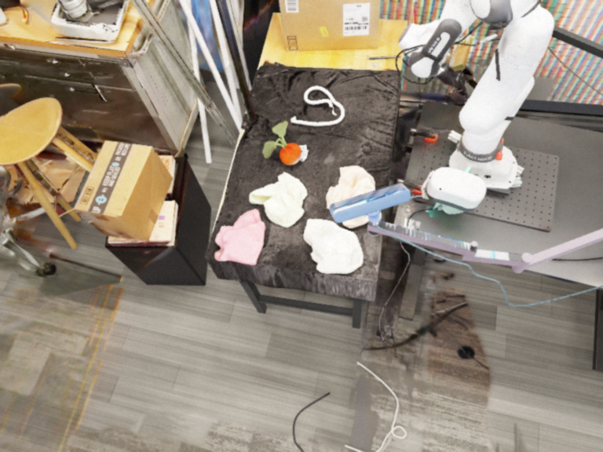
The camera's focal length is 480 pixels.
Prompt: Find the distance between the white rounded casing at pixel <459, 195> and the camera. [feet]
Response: Roughly 4.7 feet.

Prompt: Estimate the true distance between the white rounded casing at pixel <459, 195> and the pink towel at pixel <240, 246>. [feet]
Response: ~2.4 feet

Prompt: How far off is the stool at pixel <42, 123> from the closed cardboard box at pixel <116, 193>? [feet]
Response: 1.9 feet

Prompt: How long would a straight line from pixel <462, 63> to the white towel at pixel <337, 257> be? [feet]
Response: Straight line: 2.4 feet.

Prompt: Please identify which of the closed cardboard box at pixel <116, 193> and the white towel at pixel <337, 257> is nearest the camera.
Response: Going with the white towel.

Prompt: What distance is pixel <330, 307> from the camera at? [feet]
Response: Estimated at 7.3 feet.

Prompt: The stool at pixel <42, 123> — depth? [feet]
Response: Somewhere near 7.0 feet.

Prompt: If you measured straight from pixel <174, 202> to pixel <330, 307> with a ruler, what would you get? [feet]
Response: Straight line: 2.8 feet.

